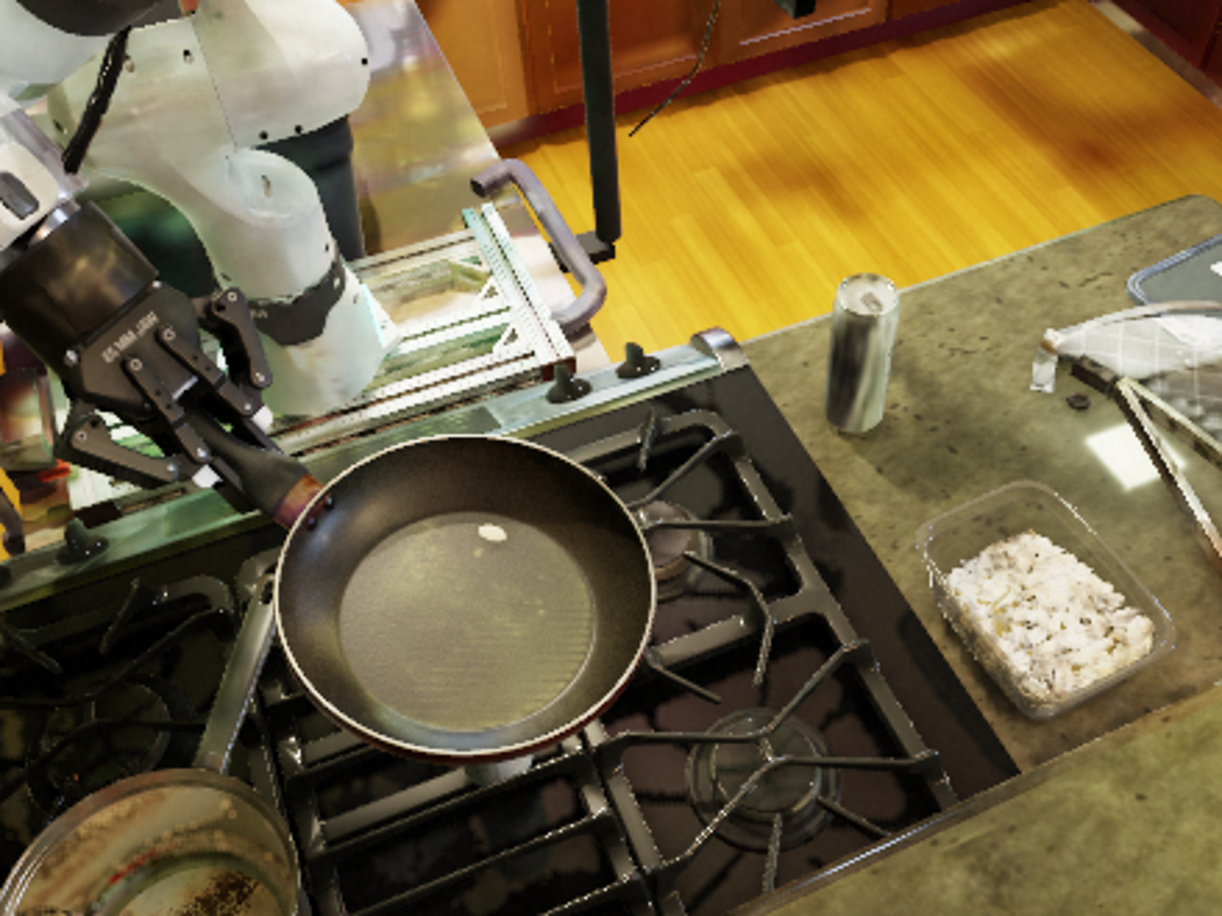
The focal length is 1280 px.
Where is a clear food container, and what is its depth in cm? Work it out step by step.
Location: (967, 535)
Edge pixels: (971, 501), (1111, 687)
Span in the image = √((1111 - 971)² + (687 - 501)²) = 233 px
Actual span ≈ 18.7 cm
Depth = focal length · actual span / span in the image = 1280 · 18.7 / 233 = 102.7 cm
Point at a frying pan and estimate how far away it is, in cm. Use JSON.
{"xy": [580, 608], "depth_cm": 72.9}
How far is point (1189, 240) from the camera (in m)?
1.336
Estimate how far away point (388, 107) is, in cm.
168.6
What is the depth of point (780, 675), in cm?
101.0
